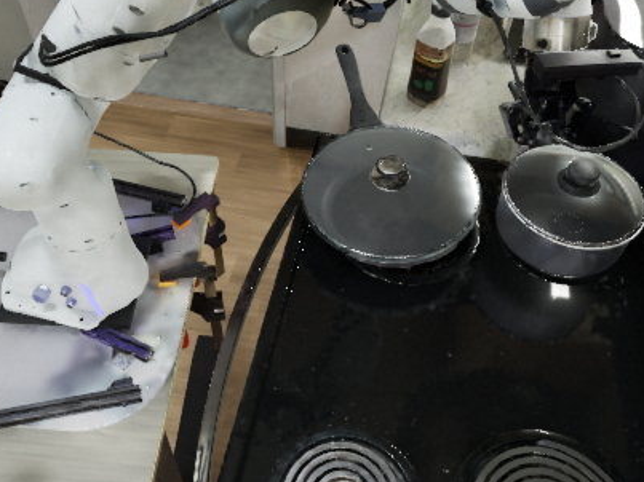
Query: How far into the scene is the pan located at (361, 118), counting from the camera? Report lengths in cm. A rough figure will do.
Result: about 110 cm
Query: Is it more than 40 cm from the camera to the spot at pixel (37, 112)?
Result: yes
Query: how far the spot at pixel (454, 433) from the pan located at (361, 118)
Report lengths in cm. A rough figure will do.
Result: about 52 cm
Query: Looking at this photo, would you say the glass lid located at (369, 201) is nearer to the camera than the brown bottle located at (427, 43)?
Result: yes
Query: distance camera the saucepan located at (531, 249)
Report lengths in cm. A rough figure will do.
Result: about 92 cm
